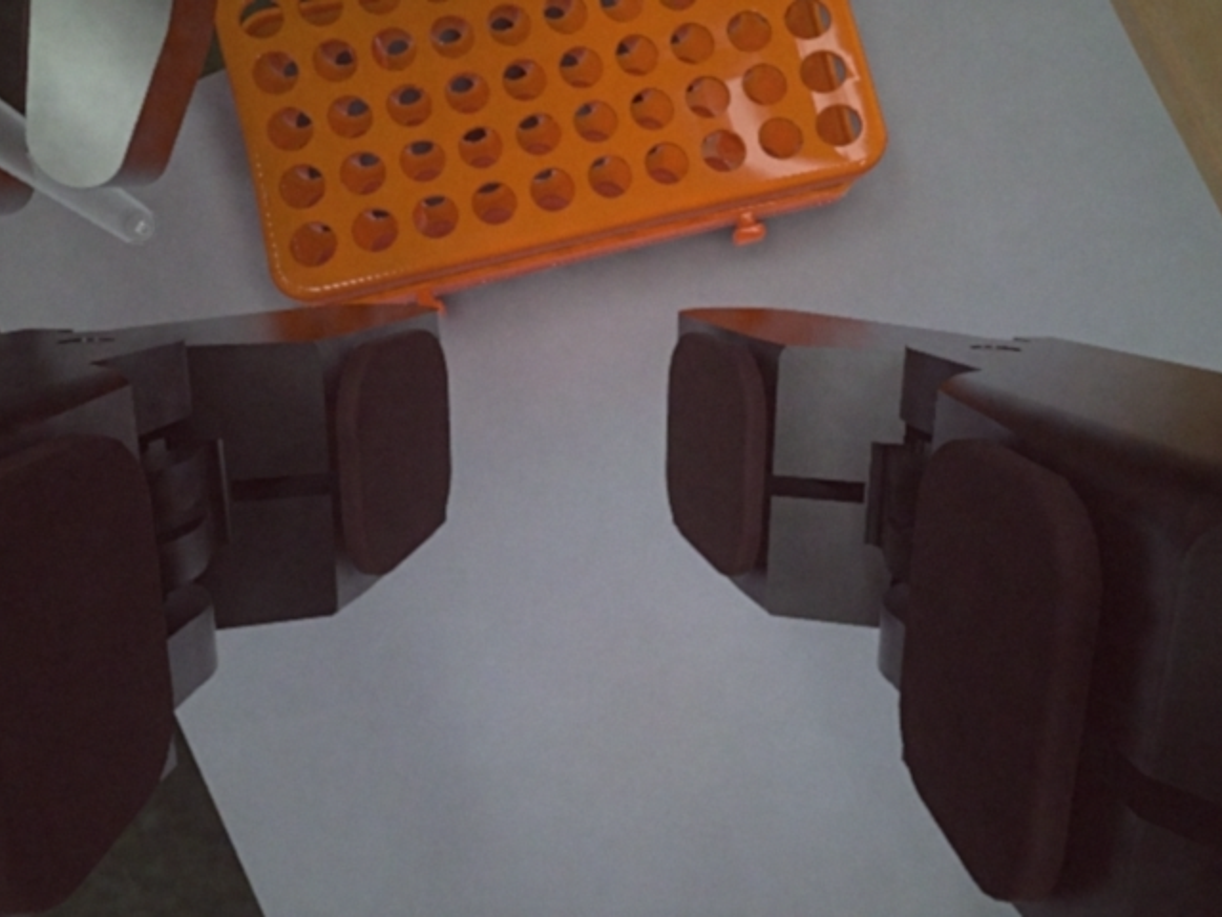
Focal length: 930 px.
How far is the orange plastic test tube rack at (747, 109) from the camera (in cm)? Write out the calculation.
Physical size ≈ 23.6 cm
Edge pixels: (248, 158), (882, 158)
Size in the image = 882 - 248 = 634 px
Distance from the camera = focal length * physical size / size in the image = 930 * 23.6 / 634 = 34.6 cm
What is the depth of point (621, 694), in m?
0.377
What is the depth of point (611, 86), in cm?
35.0
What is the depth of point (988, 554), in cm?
6.2
